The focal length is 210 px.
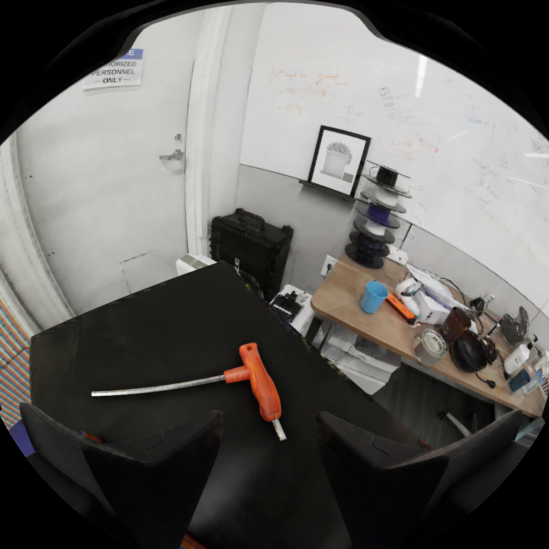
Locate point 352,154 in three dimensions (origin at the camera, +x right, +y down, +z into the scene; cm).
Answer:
(37.7, -58.0, 87.1)

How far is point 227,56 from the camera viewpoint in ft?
2.22

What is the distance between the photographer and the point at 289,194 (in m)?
1.19

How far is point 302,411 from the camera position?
0.16m

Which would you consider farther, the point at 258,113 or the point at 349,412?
the point at 258,113

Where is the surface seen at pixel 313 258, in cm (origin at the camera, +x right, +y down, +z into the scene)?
(24.6, -9.9, 131.4)

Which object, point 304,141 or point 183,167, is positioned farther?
point 183,167

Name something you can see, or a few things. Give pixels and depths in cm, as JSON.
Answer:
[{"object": "dark brown cup", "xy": [462, 323], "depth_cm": 49.1}, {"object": "filament spool", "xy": [374, 232], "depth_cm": 79.2}, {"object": "black bowl", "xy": [466, 356], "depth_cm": 50.2}]

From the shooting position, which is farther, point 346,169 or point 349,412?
point 346,169

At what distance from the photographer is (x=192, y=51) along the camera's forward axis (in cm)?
60.7

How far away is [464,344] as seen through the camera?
1.736 feet

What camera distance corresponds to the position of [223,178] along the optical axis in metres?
1.21

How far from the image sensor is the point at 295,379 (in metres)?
0.19

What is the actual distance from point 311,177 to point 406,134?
541 mm

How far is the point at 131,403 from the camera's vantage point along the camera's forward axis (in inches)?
5.30

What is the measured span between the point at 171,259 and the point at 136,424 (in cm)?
133.4

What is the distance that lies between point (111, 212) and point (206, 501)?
3.700 ft

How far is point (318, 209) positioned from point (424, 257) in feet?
2.10
